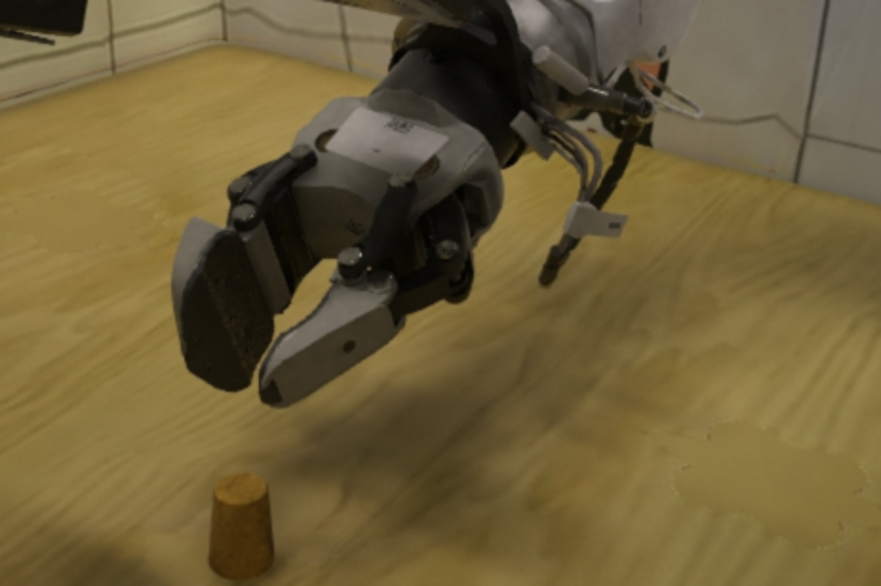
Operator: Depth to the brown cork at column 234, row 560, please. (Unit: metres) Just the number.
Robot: 0.397
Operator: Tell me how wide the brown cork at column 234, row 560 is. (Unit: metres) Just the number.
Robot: 0.020
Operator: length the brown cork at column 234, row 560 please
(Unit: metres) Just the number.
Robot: 0.036
